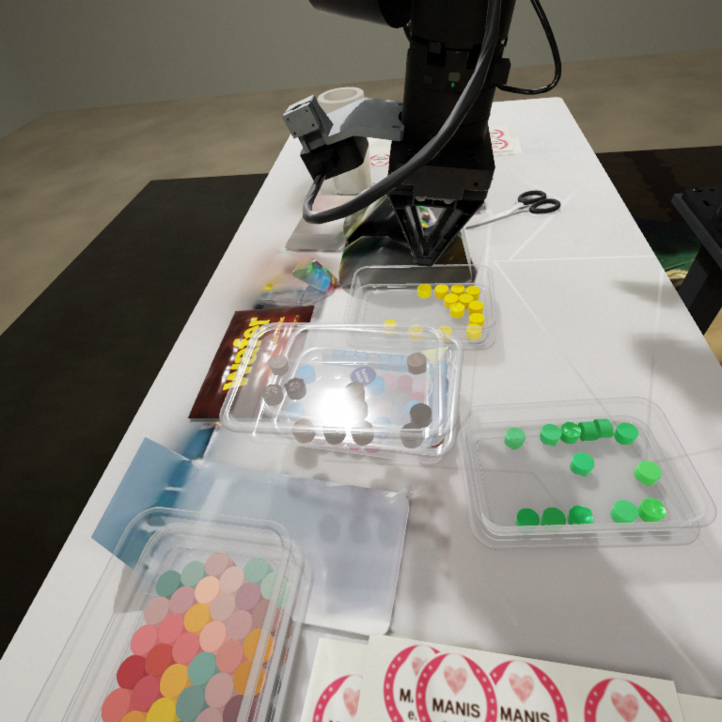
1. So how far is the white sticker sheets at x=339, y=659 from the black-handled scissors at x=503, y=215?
0.614 metres.
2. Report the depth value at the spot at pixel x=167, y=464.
0.416 metres.
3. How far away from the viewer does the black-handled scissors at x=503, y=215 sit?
0.670 metres.
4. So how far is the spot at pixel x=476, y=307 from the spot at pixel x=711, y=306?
0.382 metres.
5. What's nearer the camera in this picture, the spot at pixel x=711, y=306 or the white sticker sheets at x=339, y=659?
The white sticker sheets at x=339, y=659.
